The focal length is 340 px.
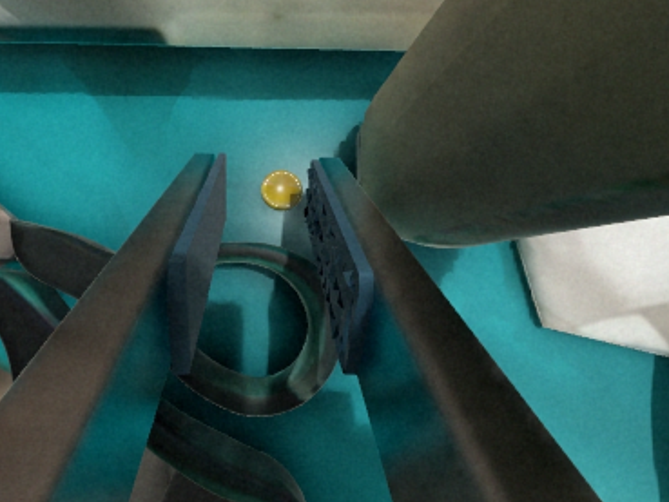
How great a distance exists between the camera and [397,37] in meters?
0.11

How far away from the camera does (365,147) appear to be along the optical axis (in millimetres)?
110

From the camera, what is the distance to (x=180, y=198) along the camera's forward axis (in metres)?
0.06

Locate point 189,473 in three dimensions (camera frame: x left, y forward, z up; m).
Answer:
(0.040, 0.094, -0.053)

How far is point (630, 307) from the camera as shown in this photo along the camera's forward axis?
13.3 cm

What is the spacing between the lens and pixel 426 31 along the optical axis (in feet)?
0.22

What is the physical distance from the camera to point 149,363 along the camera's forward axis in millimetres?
42

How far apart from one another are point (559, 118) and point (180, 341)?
0.06 metres

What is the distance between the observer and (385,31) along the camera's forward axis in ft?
0.34

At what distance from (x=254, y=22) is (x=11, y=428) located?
0.353 feet

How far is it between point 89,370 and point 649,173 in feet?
0.20

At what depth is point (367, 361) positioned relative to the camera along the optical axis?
0.177ft

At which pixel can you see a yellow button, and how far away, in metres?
(274, 194), 0.112 metres

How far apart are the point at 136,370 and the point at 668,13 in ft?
0.19

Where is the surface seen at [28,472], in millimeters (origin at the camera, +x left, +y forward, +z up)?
(21, 22, -14)
